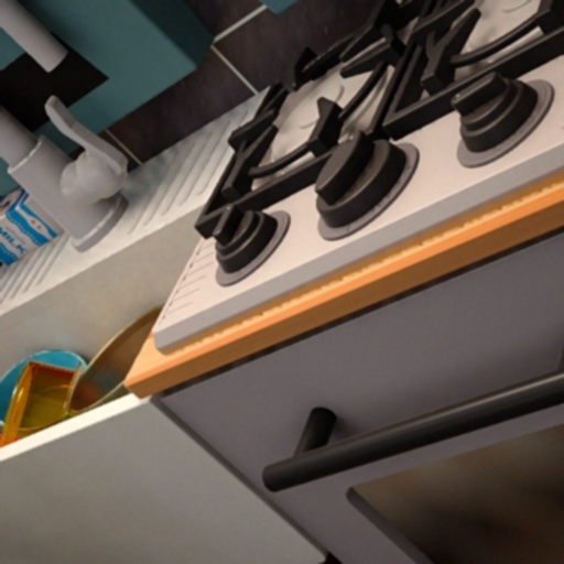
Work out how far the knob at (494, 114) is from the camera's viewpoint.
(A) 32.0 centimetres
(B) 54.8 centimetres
(B) 54.8 centimetres
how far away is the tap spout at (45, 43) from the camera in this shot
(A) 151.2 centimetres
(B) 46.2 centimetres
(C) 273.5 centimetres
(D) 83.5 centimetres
(D) 83.5 centimetres
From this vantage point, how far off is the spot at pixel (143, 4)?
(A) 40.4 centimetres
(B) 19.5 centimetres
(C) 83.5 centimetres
(C) 83.5 centimetres
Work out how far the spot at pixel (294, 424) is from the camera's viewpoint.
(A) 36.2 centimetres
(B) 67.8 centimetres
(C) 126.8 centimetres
(B) 67.8 centimetres
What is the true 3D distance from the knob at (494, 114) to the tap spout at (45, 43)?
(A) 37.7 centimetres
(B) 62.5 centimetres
(A) 37.7 centimetres
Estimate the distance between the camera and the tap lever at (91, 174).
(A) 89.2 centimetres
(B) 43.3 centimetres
(A) 89.2 centimetres
